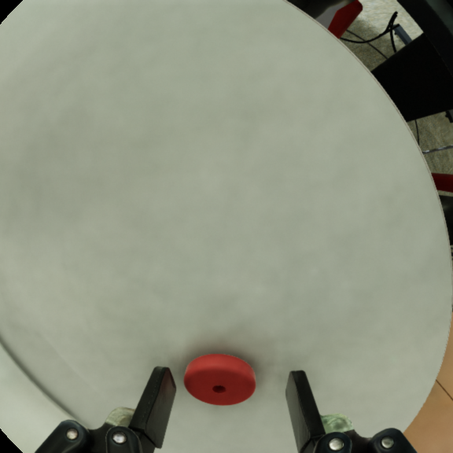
pointing at the spot at 159,233: required horizontal and vertical move
Give it in cm.
Answer:
Left: 2.7 centimetres, then up: 7.1 centimetres
pointing at the spot at 187,38: required horizontal and vertical move
Give it in cm.
Answer:
Left: 1.8 centimetres, then up: 15.7 centimetres
pointing at the spot at 130,34: required horizontal and vertical move
Give it in cm.
Answer:
Left: 4.7 centimetres, then up: 16.7 centimetres
How much more must the gripper move forward for its fingers to be level with the spot at 187,38, in cm?
Answer:
1.1 centimetres
